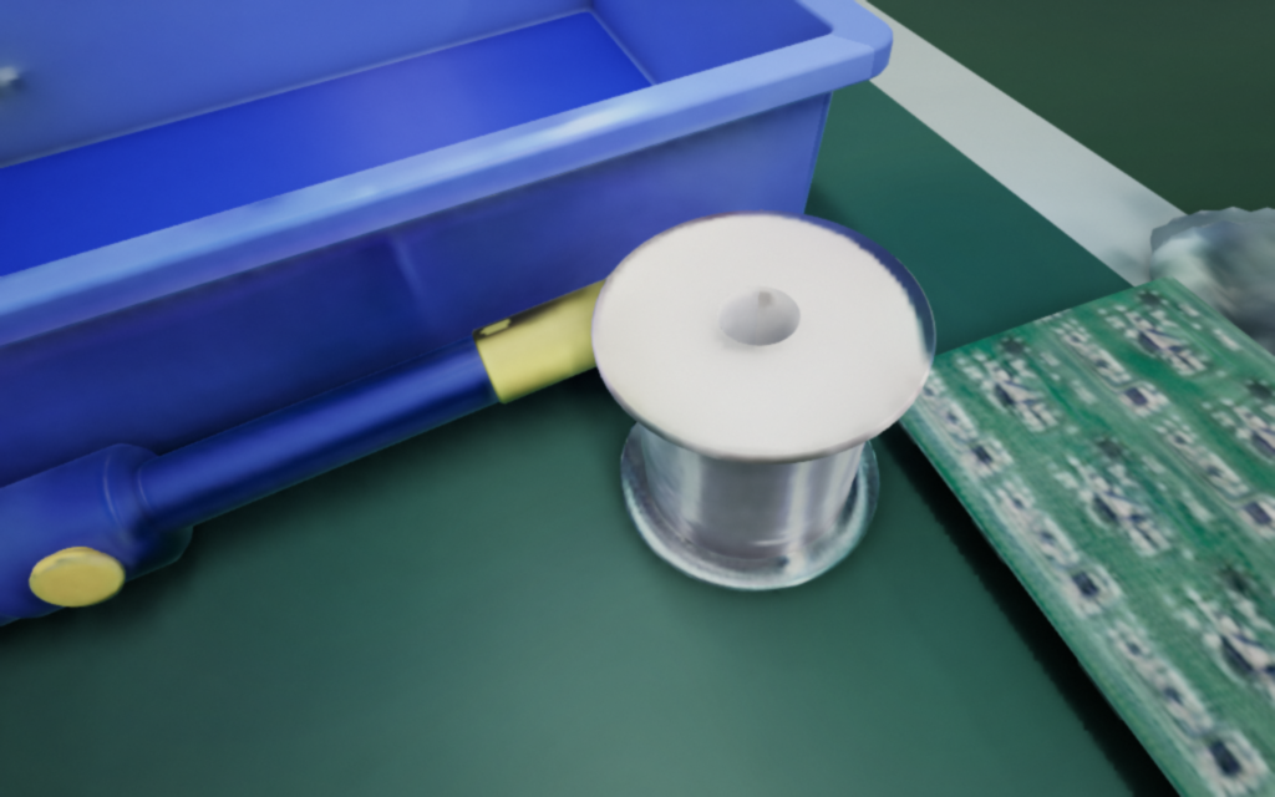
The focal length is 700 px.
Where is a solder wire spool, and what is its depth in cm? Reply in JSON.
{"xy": [701, 319], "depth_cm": 14.9}
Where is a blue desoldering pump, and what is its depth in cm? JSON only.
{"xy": [75, 507], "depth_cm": 16.8}
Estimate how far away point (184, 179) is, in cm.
30.7
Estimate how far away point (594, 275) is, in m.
0.222
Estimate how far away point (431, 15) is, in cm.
35.1
